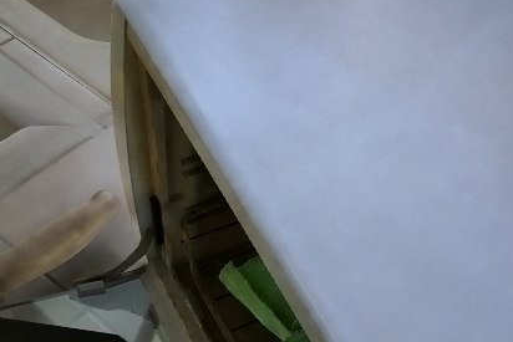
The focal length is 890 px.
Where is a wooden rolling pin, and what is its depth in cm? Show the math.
Location: (37, 251)
Edges: (42, 229), (66, 261)
Apparent size = sqrt((66 - 42)^2 + (261 - 229)^2) = 40 px
Real size: about 2.2 cm
Distance = focal length * real size / apparent size = 890 * 2.2 / 40 = 49.0 cm
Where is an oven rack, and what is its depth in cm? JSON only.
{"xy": [186, 240], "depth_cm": 45.1}
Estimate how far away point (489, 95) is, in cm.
34.4
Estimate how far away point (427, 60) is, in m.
0.355
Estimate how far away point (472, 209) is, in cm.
30.6
